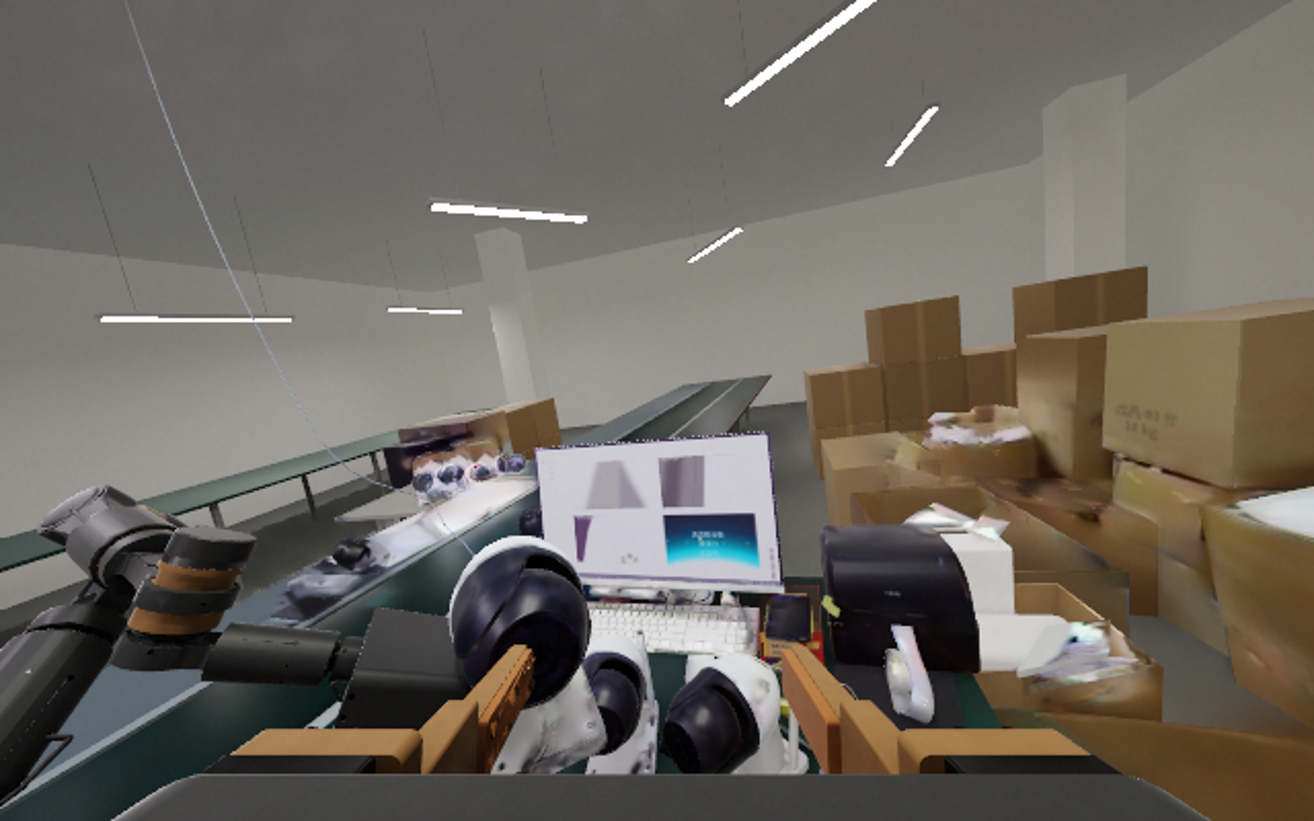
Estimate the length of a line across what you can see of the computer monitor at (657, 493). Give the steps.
Actual span ≈ 32.4 cm
Edges: (653, 439), (664, 588)
Apparent span = √((664 − 653)² + (588 − 439)²) = 149 px
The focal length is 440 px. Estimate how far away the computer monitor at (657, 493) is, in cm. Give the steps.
Depth = focal length × actual span / apparent span = 440 × 32.4 / 149 = 95.7 cm
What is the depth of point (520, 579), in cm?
34.3
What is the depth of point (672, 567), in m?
0.940
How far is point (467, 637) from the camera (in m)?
0.318
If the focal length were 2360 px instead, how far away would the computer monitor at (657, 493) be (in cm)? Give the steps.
Depth = focal length × actual span / apparent span = 2360 × 32.4 / 149 = 513.2 cm
